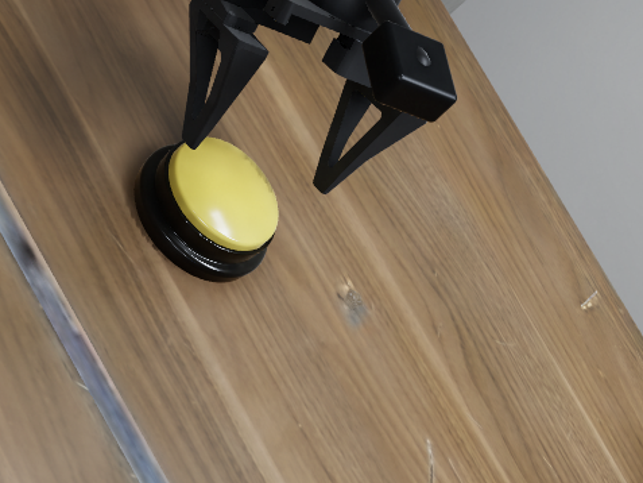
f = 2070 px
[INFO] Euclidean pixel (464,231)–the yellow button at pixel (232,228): 0.244 m
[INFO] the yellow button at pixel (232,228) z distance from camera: 1.157 m
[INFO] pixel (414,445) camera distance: 1.212 m
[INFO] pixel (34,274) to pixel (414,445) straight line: 0.258 m
